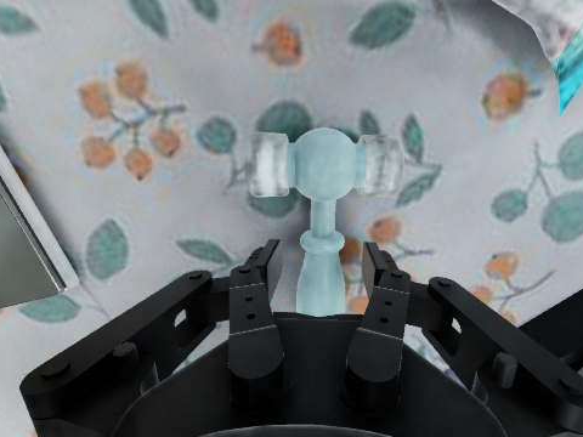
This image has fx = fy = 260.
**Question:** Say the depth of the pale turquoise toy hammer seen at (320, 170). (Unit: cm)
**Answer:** 12.2 cm

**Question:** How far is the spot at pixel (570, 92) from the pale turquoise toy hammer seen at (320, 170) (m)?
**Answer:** 0.128 m

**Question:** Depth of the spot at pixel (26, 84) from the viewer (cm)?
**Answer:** 17.2 cm

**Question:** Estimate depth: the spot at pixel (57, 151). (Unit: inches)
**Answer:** 7.1 in

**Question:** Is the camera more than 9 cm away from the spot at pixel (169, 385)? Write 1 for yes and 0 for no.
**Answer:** 0

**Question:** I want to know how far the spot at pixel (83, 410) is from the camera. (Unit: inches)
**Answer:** 2.7 in

